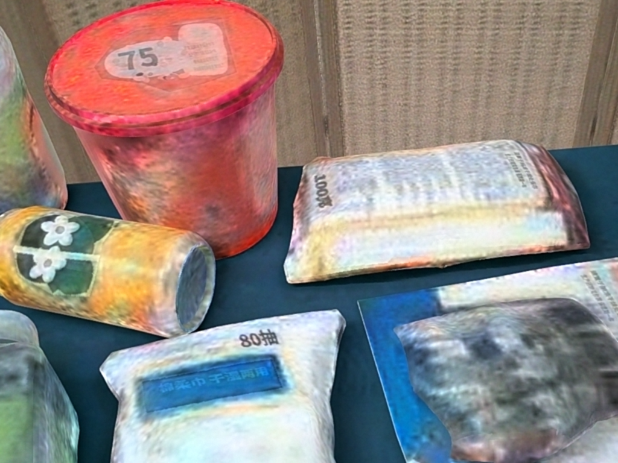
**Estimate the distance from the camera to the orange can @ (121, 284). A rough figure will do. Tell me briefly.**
It's roughly 0.34 m from the lens.

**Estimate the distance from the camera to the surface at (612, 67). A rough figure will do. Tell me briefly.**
It's roughly 1.22 m from the lens.

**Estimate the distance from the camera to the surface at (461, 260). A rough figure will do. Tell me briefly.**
It's roughly 0.38 m from the lens.

